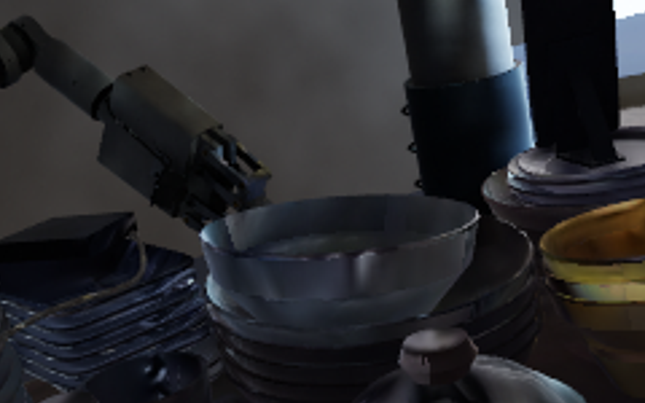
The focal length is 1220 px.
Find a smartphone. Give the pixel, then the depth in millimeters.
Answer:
[552, 4], 963 millimeters

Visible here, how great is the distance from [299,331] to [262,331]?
0.029 meters

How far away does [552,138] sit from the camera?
100.8 cm

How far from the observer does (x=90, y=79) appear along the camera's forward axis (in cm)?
108.8

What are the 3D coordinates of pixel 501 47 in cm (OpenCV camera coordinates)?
(22.4, -19.4, 156.0)

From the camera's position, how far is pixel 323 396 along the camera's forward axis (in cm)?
71.9

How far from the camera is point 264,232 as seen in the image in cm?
83.5

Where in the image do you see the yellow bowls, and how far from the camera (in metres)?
(630, 299), 0.723 metres

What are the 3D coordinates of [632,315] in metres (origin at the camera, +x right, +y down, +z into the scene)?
(0.183, 0.067, 0.724)

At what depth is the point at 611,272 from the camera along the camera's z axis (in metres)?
0.722

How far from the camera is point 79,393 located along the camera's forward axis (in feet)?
1.853

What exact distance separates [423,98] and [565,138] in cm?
57.3

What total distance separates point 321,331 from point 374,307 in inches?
1.34

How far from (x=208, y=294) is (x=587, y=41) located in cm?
39.2

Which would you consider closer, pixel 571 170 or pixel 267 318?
pixel 267 318

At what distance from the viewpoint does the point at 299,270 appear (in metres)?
0.690

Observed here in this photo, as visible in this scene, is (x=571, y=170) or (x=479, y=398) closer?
(x=479, y=398)

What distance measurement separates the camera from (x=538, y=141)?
1.006m
